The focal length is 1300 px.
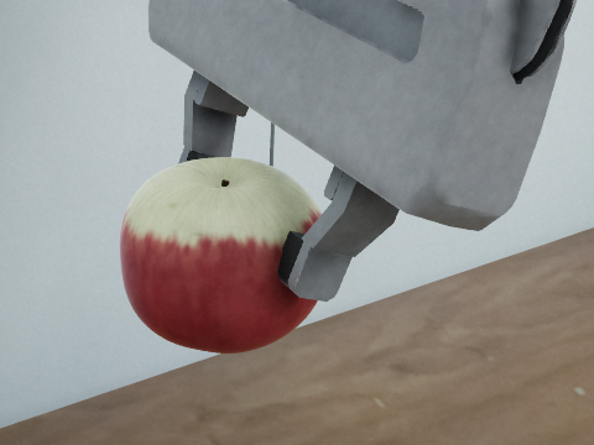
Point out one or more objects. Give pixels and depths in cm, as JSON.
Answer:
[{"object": "apple", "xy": [199, 291], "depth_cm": 43.1}]

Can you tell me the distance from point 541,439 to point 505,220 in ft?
1.010

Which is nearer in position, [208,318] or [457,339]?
[208,318]

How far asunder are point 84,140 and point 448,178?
0.367 meters

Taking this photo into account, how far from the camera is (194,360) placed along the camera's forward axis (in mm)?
808

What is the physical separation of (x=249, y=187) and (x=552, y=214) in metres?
0.575

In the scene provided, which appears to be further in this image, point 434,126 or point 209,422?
point 209,422

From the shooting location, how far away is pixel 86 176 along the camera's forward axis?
2.320 ft

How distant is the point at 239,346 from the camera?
0.446 m

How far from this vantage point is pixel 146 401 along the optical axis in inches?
26.73

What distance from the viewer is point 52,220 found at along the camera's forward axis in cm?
70.4

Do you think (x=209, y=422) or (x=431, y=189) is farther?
(x=209, y=422)

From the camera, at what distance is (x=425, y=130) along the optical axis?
1.222ft

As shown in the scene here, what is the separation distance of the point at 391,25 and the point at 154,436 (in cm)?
32.0

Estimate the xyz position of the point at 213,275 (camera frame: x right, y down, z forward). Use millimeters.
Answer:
(-28, 17, 428)

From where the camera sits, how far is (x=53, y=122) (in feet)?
2.239

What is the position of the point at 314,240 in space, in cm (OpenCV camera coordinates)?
(0.6, 0.6, 41.9)

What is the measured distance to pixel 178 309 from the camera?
437 millimetres
